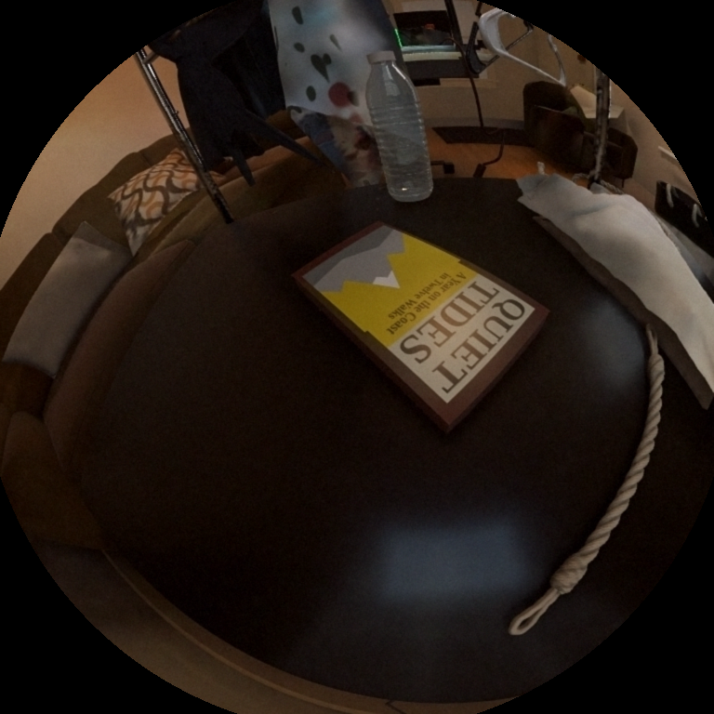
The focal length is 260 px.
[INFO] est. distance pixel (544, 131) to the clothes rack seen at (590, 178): 2030 mm
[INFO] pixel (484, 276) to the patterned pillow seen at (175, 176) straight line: 1067 mm
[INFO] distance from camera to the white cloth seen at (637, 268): 112 mm
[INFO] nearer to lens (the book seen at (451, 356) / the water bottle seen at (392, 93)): the book
